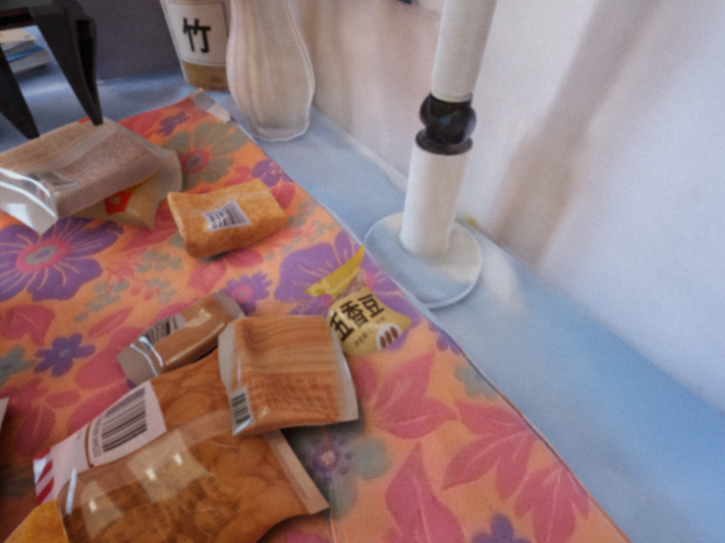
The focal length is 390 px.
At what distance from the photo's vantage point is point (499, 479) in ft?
0.732

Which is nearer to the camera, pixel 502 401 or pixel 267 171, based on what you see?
pixel 502 401

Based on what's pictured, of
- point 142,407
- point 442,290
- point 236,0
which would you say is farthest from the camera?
point 236,0

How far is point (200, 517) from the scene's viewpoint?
0.189 meters

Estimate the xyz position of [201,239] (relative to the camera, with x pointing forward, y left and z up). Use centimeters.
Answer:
(31.9, 13.2, 2.6)

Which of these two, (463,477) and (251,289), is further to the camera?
(251,289)

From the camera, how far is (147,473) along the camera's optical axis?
0.640ft

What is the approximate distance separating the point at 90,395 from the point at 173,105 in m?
0.373

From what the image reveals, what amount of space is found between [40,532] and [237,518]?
0.082 meters

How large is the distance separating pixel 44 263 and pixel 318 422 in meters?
0.279

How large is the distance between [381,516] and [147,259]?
0.892ft

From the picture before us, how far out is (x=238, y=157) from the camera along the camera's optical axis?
0.421 meters

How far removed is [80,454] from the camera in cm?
19.7

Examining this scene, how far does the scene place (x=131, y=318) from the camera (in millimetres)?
296

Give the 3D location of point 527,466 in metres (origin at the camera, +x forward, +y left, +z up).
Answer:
(0.226, -0.097, -0.114)

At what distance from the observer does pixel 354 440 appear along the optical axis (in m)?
0.239

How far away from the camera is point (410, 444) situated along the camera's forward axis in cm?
23.6
